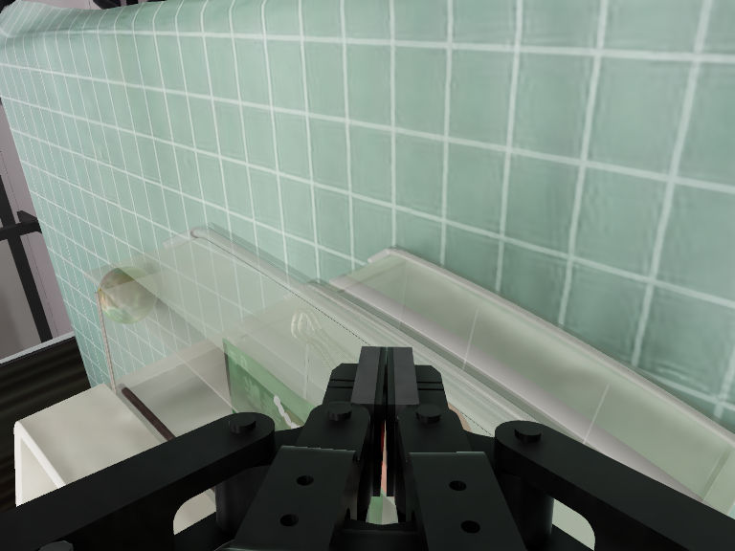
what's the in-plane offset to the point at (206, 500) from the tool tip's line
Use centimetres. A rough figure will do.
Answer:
6 left, 5 down
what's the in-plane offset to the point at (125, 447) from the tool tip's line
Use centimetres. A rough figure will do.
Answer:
9 left, 5 down
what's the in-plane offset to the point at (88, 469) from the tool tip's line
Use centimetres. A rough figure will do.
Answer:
10 left, 5 down
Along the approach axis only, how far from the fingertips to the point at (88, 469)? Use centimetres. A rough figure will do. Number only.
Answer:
3
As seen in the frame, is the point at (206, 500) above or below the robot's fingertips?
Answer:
below
